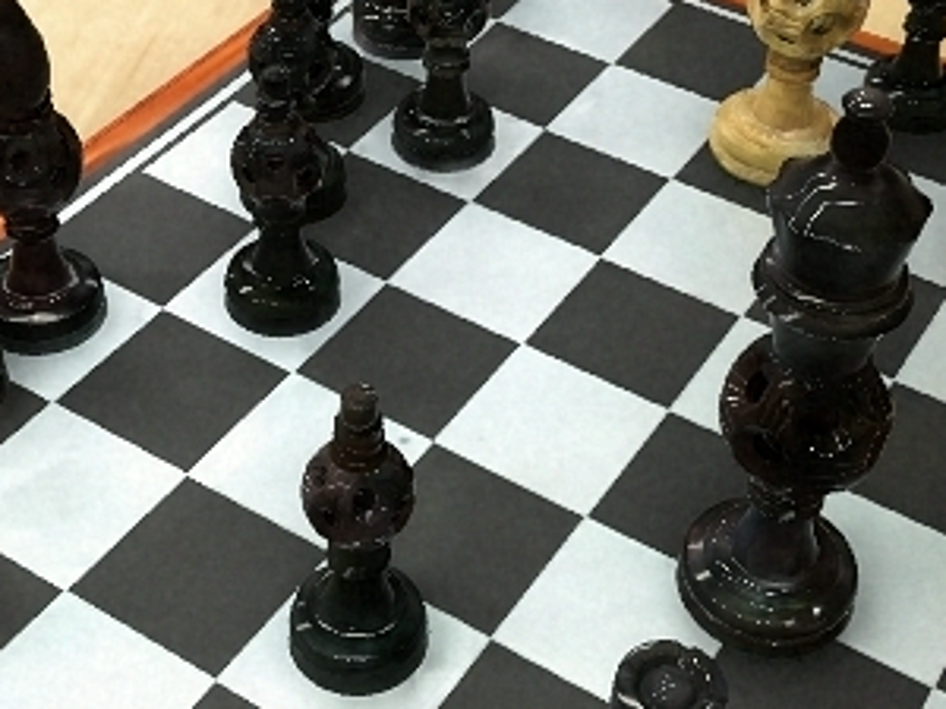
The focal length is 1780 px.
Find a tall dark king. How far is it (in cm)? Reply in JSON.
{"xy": [818, 345], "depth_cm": 31.2}
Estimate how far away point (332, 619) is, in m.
0.348
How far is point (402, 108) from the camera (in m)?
0.485
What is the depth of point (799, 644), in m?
0.355
